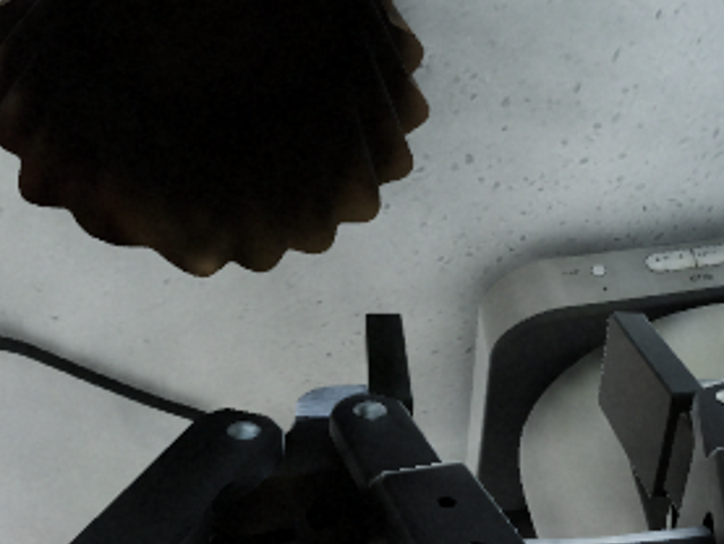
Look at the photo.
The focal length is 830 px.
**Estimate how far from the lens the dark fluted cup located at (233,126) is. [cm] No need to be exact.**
28 cm

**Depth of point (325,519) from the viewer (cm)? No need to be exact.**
12 cm

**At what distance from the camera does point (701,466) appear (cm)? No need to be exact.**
11 cm

